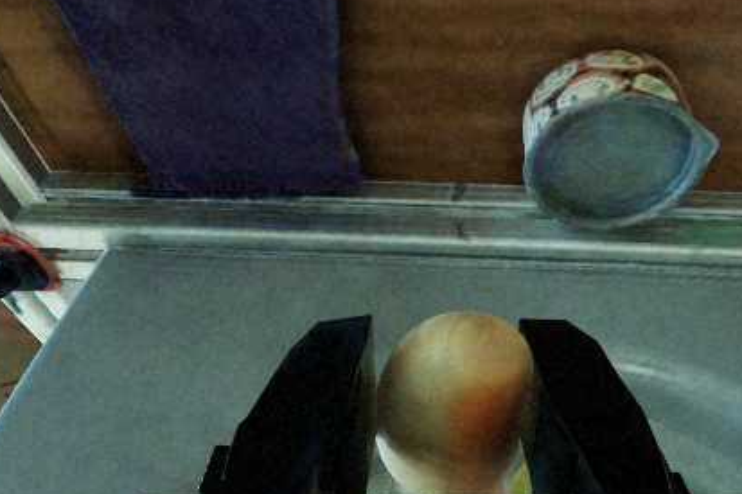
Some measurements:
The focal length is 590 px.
Question: Tell me how far the end effector's fingertips are from the dark purple towel at (176, 18). (in cm) A rough figure will do. Write numbers in words.
Answer: Seventeen centimetres

